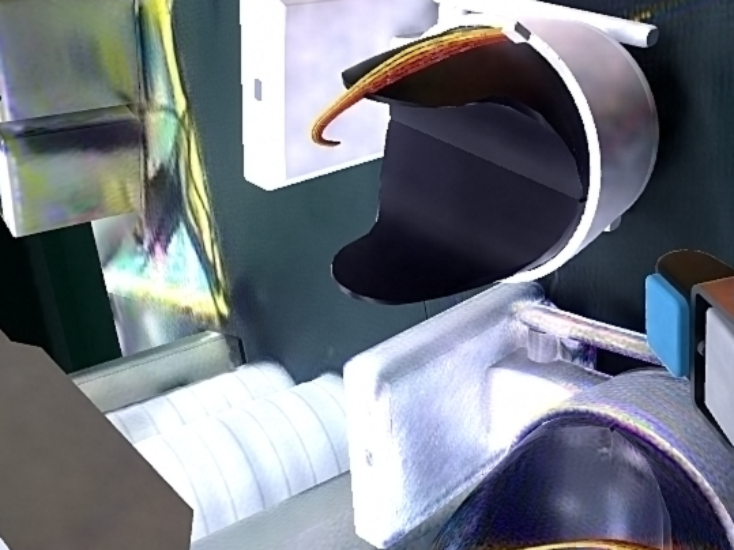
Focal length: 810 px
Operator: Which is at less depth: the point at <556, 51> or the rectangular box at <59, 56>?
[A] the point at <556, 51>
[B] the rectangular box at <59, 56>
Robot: A
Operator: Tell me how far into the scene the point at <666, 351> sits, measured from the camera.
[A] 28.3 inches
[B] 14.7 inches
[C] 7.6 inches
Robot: C
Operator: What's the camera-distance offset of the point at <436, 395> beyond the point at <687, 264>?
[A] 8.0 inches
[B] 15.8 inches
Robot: A
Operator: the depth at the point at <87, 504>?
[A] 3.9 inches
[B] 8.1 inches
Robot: A
